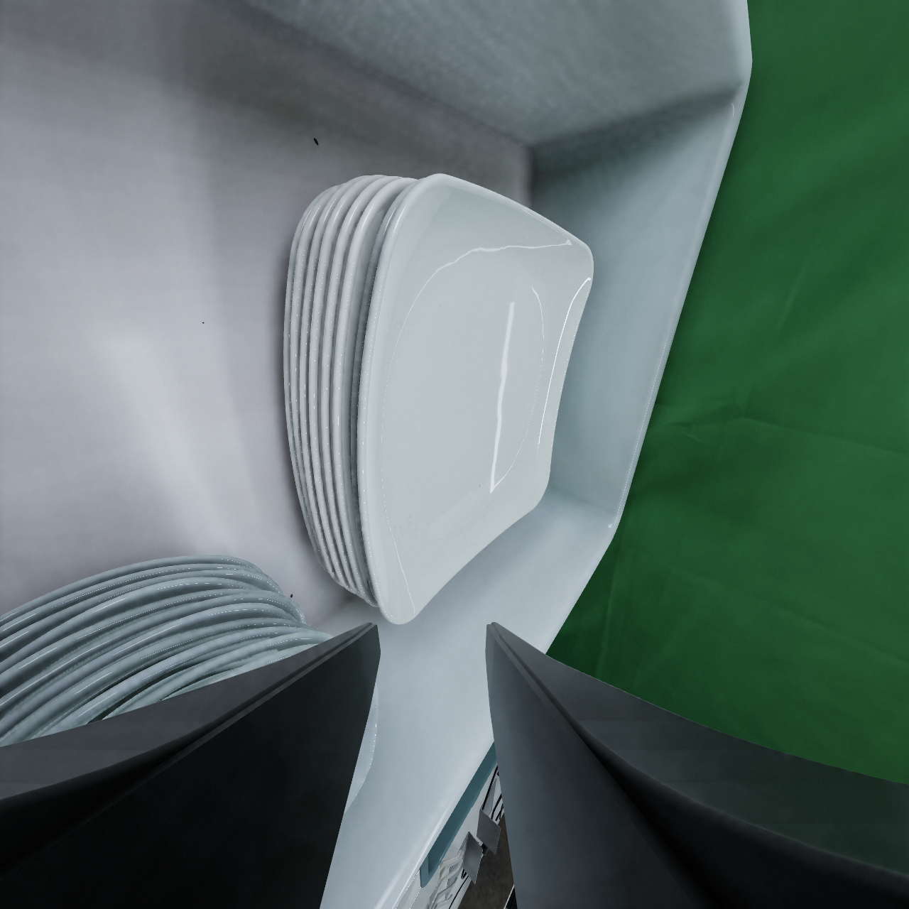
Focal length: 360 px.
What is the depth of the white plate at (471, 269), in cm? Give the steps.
Real size ≈ 24.3 cm
Edges: (408, 621), (502, 195)
Size in pixels = √((502 - 408)² + (621 - 195)²) = 436 px
Distance = focal length · real size / size in pixels = 360 · 24.3 / 436 = 20.1 cm
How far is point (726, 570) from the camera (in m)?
0.388
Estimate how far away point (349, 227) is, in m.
0.139
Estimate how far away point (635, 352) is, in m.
0.339
